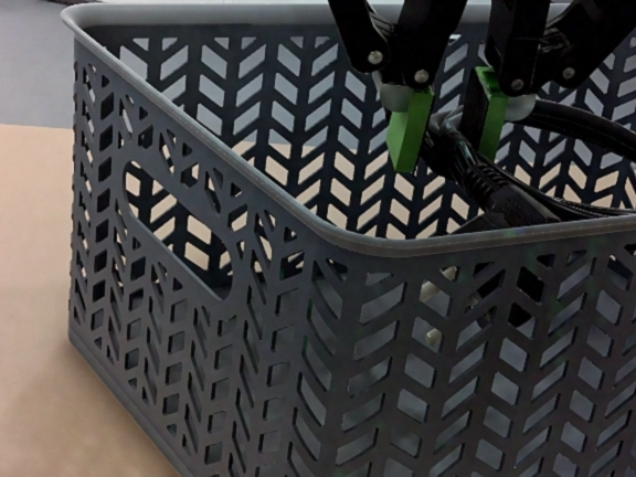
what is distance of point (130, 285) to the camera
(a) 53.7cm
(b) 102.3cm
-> (a)
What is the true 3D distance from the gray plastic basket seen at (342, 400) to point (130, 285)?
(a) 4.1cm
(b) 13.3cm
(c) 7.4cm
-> (b)
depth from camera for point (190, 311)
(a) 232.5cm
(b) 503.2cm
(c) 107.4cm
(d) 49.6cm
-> (d)
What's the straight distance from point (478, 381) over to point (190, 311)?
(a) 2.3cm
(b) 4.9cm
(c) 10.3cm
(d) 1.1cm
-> (c)
